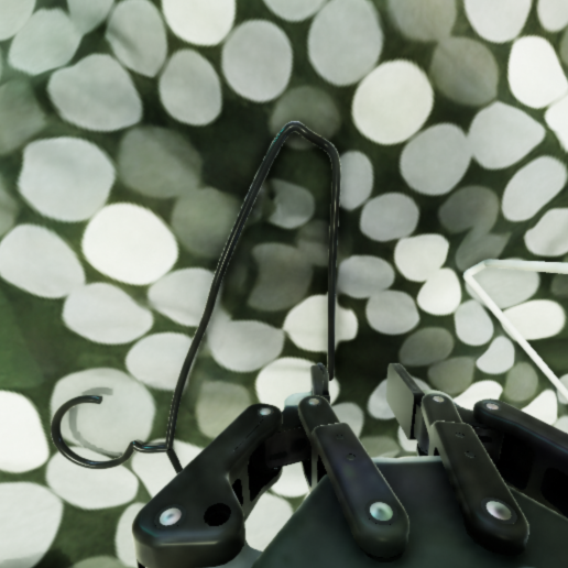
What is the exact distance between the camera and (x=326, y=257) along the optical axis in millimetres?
229

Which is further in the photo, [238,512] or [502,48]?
[502,48]

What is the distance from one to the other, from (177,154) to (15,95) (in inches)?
4.07

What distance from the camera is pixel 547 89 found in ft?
0.66

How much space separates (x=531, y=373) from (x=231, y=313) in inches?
10.93

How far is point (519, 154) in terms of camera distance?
0.20m

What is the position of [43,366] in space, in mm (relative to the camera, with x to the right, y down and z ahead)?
(-181, 67, 258)

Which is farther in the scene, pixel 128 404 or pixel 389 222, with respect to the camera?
pixel 128 404

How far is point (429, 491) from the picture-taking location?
0.07 m

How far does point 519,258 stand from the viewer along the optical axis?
237 mm

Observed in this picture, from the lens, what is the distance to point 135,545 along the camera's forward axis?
6.6 cm

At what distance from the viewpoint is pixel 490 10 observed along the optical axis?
0.20m

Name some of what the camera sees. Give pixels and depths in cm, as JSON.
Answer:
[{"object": "black hanger", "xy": [315, 138], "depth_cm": 21.7}]

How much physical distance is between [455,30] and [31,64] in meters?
0.26

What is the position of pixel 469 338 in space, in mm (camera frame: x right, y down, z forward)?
(152, 47, 240)

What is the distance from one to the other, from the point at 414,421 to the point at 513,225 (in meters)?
0.18

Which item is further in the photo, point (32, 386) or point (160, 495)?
point (32, 386)

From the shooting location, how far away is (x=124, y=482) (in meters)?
0.28
